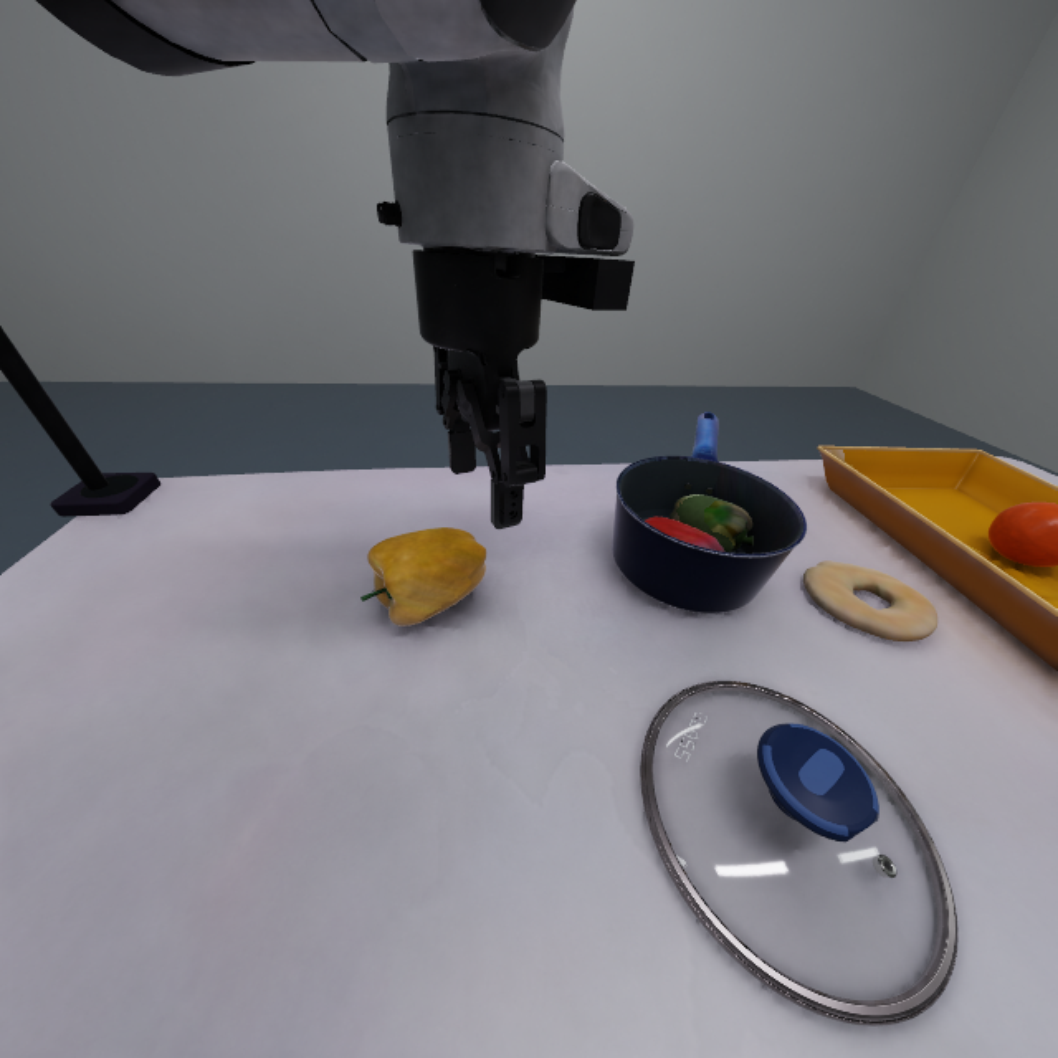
the yellow bell pepper at pixel (437,571) aperture needed: 4 inches.
the clear glass lid distance to camera: 8 inches.
the beige ring-shaped bread at pixel (852,610) depth estimate: 15 inches.
Euclidean the clear glass lid at pixel (786,900)–the blue saucepan at pixel (670,569): 8 inches.
